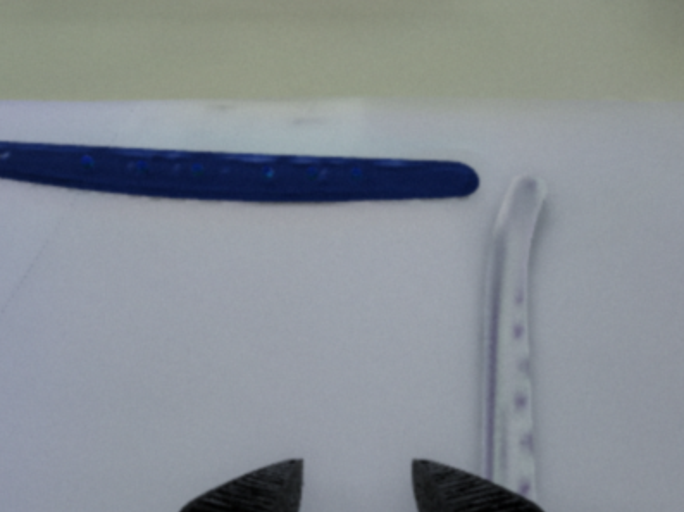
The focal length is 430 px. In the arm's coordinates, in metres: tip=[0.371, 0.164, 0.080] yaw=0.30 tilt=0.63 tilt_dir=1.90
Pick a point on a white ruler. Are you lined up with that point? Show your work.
White ruler: pixel (500, 385)
Spot straight below the gripper: (357, 483)
Gap right in the picture ~ 0.071 m
Gap up in the picture ~ 0.040 m
Picture right, in the arm's axes = (cos(yaw), sin(yaw)) = (cos(0.30), sin(0.30)) = (0.955, 0.296)
Picture up, in the arm's axes = (-sin(yaw), cos(yaw)) = (-0.296, 0.955)
Move = gap right * picture right + gap up * picture up = 0.071 * (0.955, 0.296) + 0.040 * (-0.296, 0.955) = (0.056, 0.059) m
Target = tip + move = (0.371, 0.164) + (0.056, 0.059) = (0.427, 0.223) m
Distance to move = sqrt(0.056**2 + 0.059**2) = 0.081 m
Lined up (within 0.02 m)? 0.081 >= 0.02, so no
